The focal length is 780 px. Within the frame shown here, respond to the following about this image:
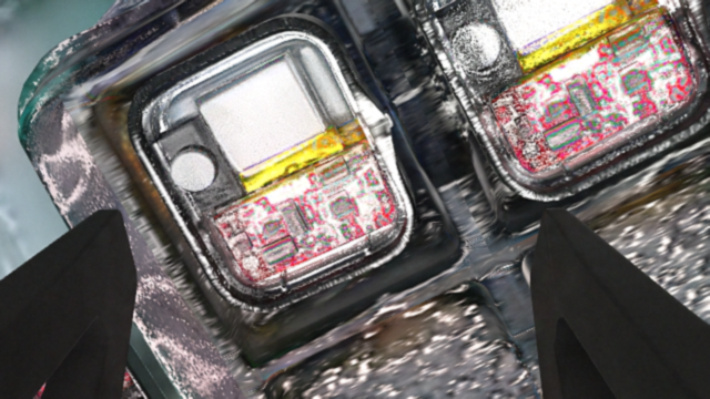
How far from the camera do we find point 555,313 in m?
0.099

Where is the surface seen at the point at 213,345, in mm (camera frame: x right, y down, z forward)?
(-24, 25, 135)

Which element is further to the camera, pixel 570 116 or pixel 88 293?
pixel 570 116

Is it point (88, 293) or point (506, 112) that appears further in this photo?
point (506, 112)

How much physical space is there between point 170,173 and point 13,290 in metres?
0.052

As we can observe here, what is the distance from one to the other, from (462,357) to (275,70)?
0.200 ft

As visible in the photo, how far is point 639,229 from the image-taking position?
0.445ft

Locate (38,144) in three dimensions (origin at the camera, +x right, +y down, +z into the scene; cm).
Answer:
(-5.1, -0.9, 12.5)

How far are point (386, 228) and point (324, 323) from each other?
19mm

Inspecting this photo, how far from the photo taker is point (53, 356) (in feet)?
0.273

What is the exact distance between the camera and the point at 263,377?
5.38 inches

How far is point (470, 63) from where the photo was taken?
0.121 m

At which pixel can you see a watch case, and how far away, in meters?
(265, 186), 0.133 meters

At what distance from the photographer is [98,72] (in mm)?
123

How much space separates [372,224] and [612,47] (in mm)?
48

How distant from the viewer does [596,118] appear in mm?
125

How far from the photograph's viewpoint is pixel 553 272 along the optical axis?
100 mm
